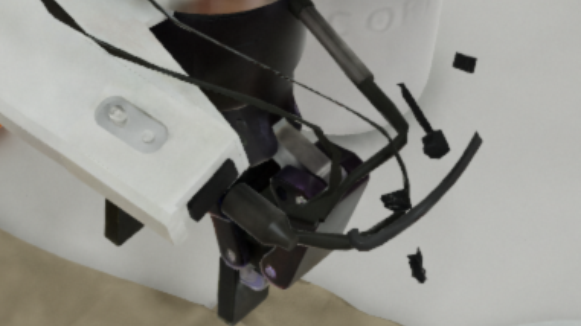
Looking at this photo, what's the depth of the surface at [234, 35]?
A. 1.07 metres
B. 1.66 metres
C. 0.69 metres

A

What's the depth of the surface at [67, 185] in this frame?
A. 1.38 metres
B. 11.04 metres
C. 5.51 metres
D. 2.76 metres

A

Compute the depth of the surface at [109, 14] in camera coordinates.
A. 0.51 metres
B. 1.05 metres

B

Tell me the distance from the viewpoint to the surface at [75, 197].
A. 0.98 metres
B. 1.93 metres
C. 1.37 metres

C

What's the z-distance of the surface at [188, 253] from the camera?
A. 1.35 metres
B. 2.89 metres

A

